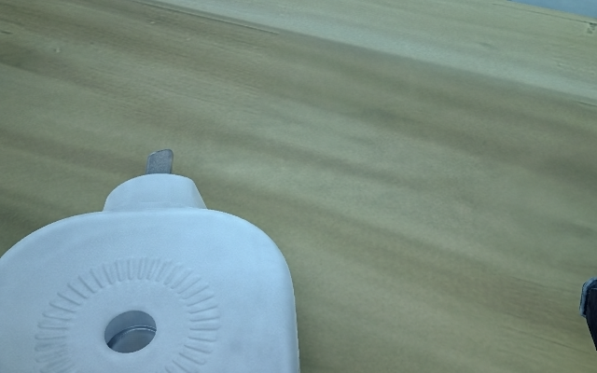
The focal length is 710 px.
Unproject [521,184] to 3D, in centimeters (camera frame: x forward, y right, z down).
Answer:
(20.0, 6.3, -0.1)

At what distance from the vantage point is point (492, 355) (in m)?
0.159

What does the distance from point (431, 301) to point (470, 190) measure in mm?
42

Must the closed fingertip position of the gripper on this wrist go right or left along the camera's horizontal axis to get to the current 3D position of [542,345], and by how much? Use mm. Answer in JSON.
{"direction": "right", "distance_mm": 60}

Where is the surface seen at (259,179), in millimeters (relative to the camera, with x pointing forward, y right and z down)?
(201, -11, -2)

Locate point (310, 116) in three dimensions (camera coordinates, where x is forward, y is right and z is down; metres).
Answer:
(0.222, 0.004, -0.022)

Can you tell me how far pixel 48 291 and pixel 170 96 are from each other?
0.390ft

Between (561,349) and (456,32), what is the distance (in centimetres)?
13.4

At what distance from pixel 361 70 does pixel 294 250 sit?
0.083m

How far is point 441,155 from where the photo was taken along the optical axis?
20.8 cm

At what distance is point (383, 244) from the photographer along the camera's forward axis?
0.601ft

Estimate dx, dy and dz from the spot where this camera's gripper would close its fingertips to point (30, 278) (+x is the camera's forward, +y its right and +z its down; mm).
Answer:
(33, -42, -1)

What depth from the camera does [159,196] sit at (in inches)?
5.71

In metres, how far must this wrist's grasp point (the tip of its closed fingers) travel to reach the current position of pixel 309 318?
0.080

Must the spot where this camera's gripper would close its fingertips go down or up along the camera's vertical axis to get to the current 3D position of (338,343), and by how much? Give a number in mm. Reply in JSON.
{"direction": "down", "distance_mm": 19}

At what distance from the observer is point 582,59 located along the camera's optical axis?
0.802ft

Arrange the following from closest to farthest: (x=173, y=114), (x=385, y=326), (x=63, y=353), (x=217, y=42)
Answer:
(x=63, y=353) → (x=385, y=326) → (x=173, y=114) → (x=217, y=42)

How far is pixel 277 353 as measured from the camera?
0.110 meters

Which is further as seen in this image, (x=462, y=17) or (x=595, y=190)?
(x=462, y=17)

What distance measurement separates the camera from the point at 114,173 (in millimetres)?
203

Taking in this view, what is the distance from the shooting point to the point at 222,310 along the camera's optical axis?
117mm

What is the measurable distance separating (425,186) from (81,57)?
0.421 feet

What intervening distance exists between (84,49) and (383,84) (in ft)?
0.346

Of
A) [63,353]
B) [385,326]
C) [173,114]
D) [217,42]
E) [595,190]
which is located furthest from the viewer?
[217,42]

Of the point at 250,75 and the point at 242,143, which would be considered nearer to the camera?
the point at 242,143

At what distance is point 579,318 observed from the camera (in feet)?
0.547
